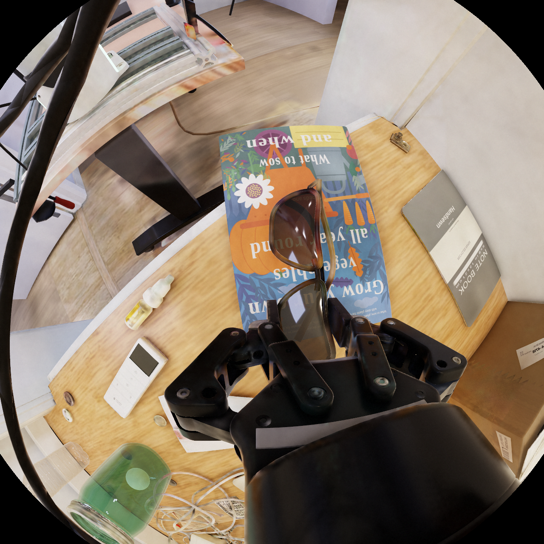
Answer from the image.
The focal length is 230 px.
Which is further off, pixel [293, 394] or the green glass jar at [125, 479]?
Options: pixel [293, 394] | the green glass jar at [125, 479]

the green glass jar at [125, 479]

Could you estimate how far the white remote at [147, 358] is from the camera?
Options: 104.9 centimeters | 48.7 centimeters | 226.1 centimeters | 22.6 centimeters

22.6 centimeters

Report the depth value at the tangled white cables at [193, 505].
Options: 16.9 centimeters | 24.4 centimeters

16.9 centimeters

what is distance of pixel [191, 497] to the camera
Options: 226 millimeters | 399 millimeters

226 millimeters

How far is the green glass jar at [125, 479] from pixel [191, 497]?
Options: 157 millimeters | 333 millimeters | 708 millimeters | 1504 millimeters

157 millimeters

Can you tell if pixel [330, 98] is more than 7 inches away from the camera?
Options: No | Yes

Yes

